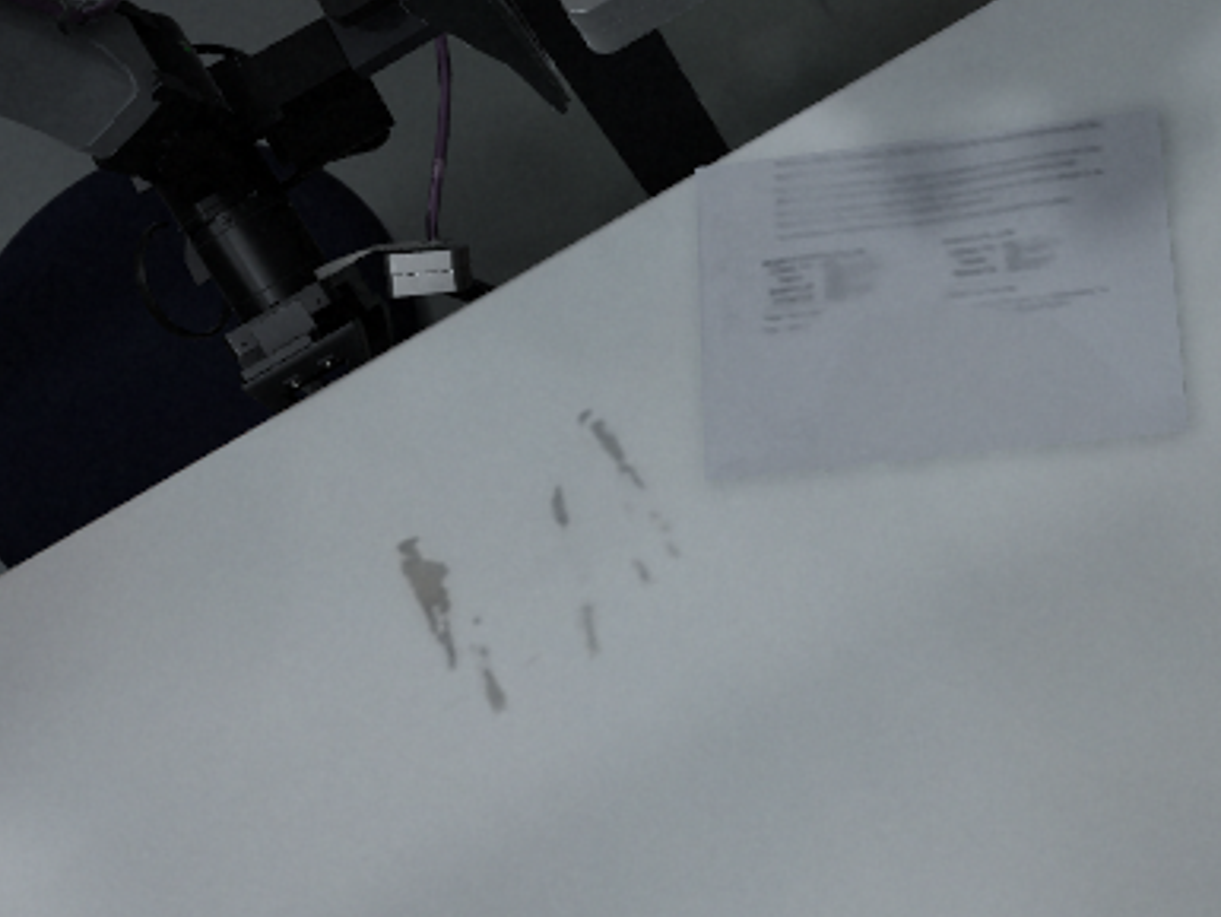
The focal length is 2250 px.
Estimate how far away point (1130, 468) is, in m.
0.952
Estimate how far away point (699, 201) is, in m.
1.020
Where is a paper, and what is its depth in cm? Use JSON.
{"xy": [845, 356], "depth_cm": 98.7}
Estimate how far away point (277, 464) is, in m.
1.026
